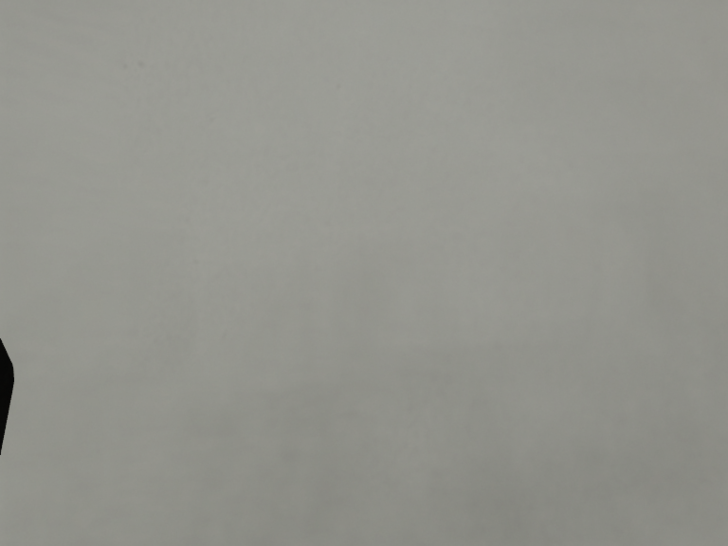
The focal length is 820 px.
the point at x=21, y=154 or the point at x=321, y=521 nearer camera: point at x=321, y=521
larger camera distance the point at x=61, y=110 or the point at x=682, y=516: point at x=61, y=110
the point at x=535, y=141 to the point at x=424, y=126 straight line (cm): 3.8
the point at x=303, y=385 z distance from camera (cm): 22.9
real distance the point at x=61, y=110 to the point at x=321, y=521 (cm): 17.3
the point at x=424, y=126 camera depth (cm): 28.1
